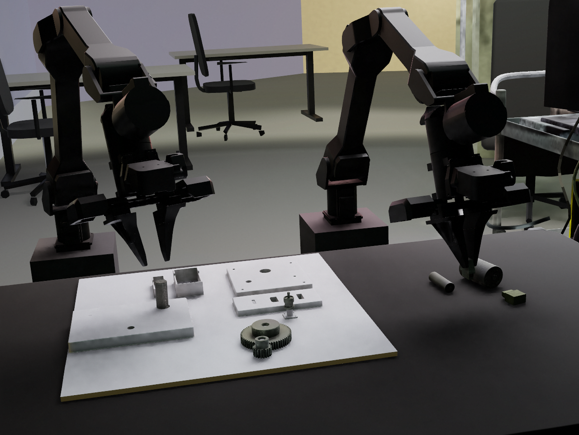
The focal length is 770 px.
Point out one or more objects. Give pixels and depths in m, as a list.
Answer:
- larger grey peg (163,294): 1.021 m
- white task board (198,341): 0.953 m
- rectangular plug (516,295): 1.036 m
- small grey gear (260,350): 0.898 m

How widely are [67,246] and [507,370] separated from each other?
0.816 meters

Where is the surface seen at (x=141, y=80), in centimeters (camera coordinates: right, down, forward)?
(-17.9, -16.5, 92.9)

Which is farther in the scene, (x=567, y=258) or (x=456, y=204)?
(x=567, y=258)

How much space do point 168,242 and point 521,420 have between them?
0.493 metres

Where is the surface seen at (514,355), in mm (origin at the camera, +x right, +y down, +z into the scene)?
(262, 160, 895)

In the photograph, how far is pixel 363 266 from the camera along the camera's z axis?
1212mm

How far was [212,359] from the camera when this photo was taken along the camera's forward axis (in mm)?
904

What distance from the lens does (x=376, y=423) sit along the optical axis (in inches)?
30.12

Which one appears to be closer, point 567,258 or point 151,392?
point 151,392

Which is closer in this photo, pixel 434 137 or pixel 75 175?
pixel 434 137

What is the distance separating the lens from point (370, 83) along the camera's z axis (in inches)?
50.86

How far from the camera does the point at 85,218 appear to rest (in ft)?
3.098

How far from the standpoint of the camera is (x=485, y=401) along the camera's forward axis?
796 mm

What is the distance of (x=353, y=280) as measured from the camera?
115.2cm

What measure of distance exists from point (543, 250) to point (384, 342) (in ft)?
1.466

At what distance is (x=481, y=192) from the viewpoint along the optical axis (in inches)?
37.28

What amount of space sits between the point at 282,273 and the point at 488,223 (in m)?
1.337
